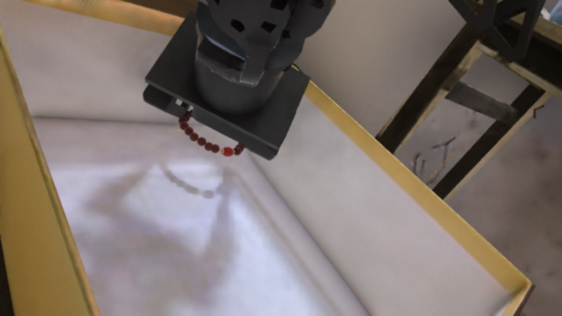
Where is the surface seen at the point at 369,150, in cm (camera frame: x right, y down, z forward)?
(7.5, -0.7, 30.6)

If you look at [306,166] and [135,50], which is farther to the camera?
[306,166]

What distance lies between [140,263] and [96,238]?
33 millimetres

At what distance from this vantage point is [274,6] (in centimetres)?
13.5

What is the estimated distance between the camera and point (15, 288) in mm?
163

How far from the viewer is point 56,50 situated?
0.269 meters

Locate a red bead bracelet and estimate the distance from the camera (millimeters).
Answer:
[209,146], 318 millimeters

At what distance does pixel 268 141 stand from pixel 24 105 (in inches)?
5.79

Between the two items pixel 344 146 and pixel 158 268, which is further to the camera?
pixel 344 146

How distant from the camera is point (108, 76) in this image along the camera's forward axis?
30.6cm

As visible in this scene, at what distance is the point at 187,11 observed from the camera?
55.09 inches

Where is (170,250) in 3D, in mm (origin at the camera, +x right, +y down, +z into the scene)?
(-78, 65, 255)

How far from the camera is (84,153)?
28.8cm

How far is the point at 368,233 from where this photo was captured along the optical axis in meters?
0.304

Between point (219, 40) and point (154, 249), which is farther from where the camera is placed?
point (154, 249)

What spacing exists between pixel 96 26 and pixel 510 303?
0.344m

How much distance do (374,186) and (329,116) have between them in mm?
77

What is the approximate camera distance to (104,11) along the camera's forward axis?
0.271 m
